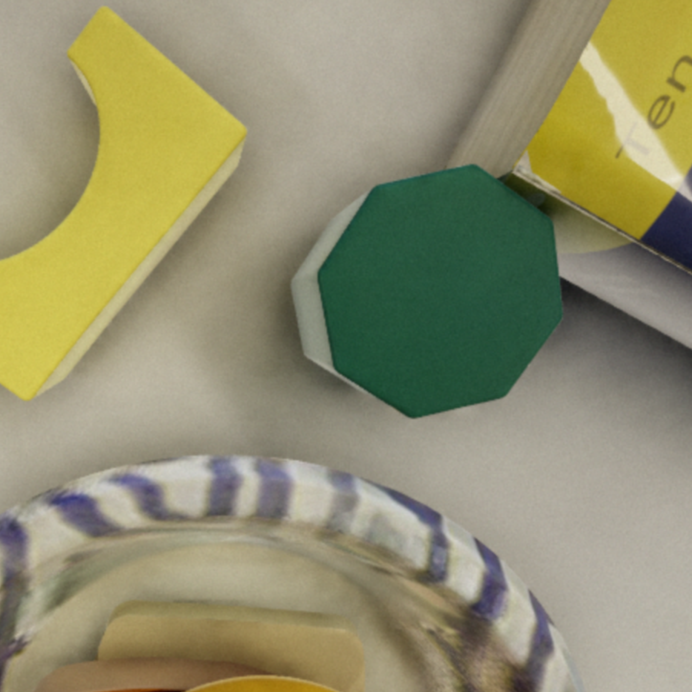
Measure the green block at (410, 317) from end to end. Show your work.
True span ~ 3.8 cm
Endpoints: (358, 389), (507, 187)
Span in the image = sqrt((507 - 358)**2 + (389 - 187)**2) = 251 px
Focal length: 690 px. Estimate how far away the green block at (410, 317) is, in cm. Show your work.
Distance from the camera = focal length * true span / span in the image = 690 * 3.8 / 251 = 10.4 cm
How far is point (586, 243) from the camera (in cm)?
11.5
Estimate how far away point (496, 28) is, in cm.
13.9
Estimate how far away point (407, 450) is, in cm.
15.6
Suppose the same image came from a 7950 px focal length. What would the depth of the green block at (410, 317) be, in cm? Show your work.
Distance from the camera = focal length * true span / span in the image = 7950 * 3.8 / 251 = 120.4 cm
